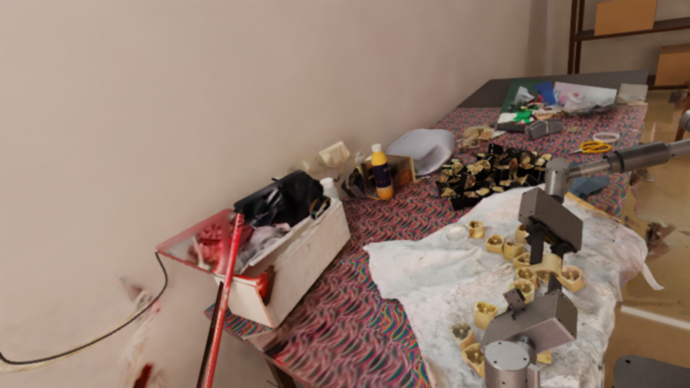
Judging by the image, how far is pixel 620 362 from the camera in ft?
3.559

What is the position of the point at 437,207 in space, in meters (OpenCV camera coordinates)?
(0.340, 0.051, 1.312)

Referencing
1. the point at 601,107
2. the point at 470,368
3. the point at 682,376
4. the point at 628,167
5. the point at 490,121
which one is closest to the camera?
the point at 470,368

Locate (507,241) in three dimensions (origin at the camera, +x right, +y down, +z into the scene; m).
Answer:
(0.479, 0.139, 1.051)

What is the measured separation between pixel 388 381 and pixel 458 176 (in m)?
0.872

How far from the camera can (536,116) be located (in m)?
1.813

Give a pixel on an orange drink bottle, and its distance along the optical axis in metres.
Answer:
(376, 163), 1.385 metres

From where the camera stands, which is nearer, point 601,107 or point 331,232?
point 331,232

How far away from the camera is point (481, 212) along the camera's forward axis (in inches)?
45.57

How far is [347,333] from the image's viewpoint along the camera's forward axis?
0.897m

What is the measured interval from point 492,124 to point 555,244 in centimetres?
124.7

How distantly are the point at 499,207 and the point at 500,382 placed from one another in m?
0.805

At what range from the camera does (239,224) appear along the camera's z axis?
94.6 cm

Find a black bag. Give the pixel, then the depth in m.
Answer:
(283, 205), 1.104 m

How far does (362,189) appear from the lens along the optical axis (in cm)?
147.9

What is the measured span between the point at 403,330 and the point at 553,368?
31.6 centimetres

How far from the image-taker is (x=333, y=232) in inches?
45.88

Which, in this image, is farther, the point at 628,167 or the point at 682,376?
the point at 682,376

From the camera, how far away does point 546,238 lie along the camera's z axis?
80.4 centimetres
